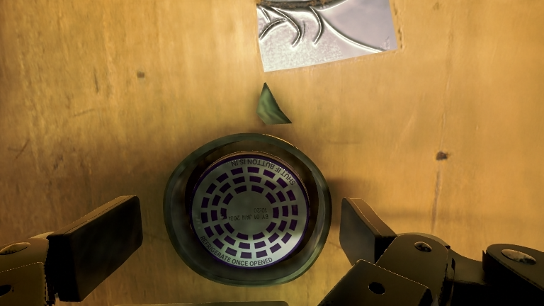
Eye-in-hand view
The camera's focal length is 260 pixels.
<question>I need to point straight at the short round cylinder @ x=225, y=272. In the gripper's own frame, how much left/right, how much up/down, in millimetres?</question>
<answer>12 millimetres left and 40 millimetres down</answer>
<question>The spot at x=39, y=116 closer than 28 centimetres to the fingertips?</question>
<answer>yes</answer>
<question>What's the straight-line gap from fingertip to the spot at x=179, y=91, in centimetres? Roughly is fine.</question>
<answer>7 centimetres</answer>
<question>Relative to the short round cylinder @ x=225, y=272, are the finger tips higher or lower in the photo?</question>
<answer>higher</answer>
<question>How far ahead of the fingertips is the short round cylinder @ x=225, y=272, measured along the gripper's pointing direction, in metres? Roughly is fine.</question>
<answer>0.01 metres</answer>
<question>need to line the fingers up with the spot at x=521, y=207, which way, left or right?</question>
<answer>right</answer>
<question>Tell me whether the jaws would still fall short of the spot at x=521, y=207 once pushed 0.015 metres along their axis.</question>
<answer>yes</answer>
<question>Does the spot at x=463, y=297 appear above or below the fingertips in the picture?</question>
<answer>below</answer>
